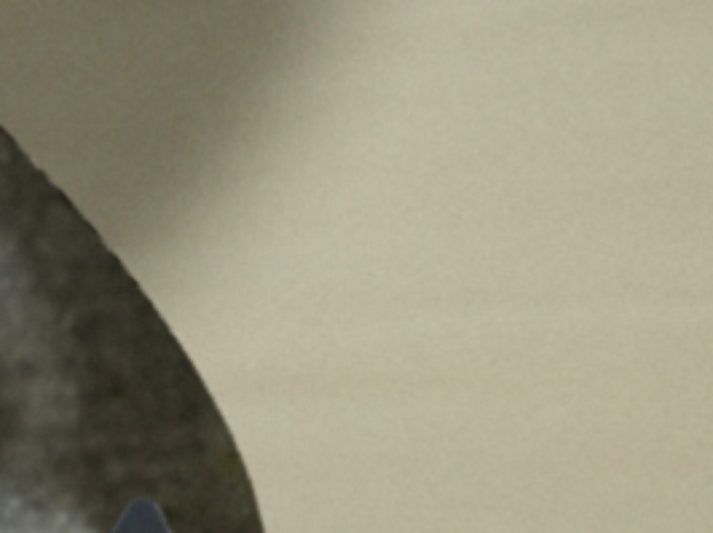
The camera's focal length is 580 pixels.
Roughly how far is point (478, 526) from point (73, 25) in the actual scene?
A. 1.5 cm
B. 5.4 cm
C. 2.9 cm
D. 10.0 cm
D
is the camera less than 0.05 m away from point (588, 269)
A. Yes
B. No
B
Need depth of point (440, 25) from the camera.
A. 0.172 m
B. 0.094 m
B
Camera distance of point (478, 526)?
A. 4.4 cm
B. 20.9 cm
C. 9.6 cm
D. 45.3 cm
C
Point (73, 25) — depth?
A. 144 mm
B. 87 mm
B
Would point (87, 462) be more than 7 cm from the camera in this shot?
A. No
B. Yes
B
